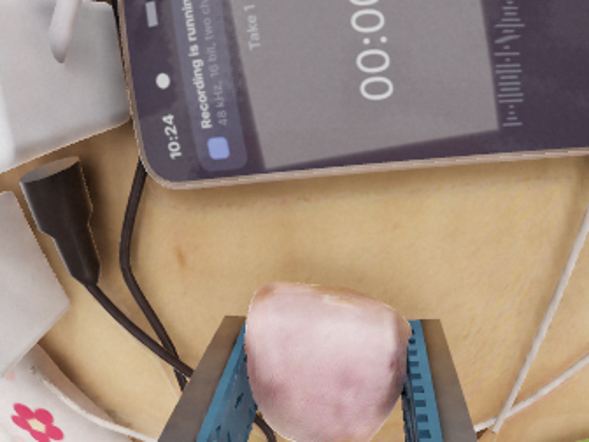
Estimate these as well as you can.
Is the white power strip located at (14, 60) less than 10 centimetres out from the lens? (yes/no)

Yes

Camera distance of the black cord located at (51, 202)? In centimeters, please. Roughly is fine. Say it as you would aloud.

Eleven centimetres

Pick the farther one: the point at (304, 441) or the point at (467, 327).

The point at (467, 327)

